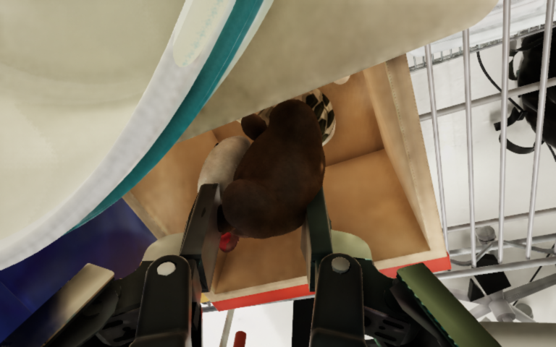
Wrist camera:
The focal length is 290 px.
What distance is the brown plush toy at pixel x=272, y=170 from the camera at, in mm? 105 mm, roughly.
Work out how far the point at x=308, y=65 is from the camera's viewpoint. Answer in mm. Around 73 mm.
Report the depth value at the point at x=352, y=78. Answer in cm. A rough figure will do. That's 17 cm.
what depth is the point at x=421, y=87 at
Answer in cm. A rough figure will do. Maybe 88 cm.
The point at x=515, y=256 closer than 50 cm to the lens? no
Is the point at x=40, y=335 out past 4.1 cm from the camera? yes
